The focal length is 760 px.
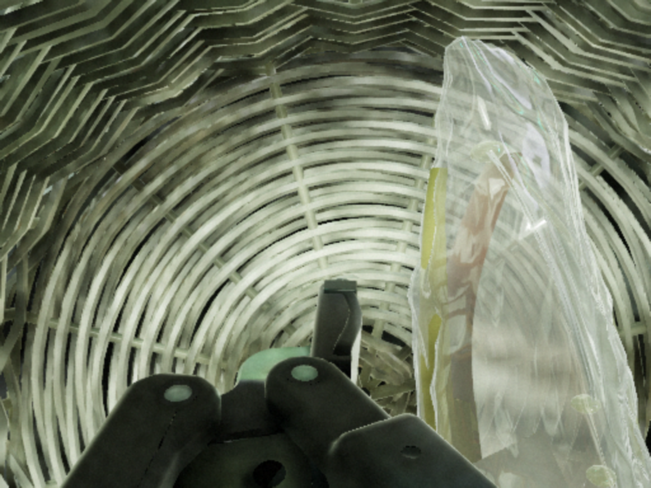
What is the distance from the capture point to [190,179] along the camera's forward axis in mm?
188

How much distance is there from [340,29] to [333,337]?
75 millimetres

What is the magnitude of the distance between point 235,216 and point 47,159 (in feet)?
0.155

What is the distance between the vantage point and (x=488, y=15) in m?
0.158

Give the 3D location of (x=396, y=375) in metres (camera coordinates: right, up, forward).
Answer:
(0.018, -0.034, 0.195)

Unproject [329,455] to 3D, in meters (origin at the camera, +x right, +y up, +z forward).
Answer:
(0.001, -0.027, 0.097)

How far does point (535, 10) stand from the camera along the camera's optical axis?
15.5 centimetres

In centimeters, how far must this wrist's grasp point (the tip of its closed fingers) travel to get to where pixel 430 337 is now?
1.8

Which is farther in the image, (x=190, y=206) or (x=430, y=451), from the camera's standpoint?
(x=190, y=206)

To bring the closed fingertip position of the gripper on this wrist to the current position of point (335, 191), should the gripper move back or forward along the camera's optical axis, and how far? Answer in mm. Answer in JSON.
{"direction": "forward", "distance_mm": 26}

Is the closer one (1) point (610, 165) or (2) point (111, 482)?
(2) point (111, 482)

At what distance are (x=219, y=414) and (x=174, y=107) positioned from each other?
0.095m

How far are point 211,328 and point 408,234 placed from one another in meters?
0.055

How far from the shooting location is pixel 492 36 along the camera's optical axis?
0.558 ft

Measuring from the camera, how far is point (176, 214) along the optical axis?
191 millimetres

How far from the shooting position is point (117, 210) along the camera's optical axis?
0.191 m

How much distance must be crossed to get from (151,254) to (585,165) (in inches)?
4.38

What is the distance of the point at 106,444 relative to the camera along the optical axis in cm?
9.8

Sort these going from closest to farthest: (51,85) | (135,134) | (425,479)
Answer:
(425,479)
(51,85)
(135,134)

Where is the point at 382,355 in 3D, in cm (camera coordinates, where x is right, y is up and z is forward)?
(1.4, -2.8, 19.5)

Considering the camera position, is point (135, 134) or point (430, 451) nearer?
point (430, 451)

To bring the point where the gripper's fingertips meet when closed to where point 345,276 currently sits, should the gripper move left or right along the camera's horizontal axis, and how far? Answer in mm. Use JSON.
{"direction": "left", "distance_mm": 35}

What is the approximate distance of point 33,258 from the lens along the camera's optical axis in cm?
18.9

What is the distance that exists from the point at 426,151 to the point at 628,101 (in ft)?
0.155

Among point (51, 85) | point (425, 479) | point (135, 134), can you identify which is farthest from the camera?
point (135, 134)

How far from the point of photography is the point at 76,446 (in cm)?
19.3

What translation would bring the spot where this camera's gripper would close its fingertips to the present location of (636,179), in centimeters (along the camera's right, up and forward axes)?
(3.8, 3.1, 2.6)
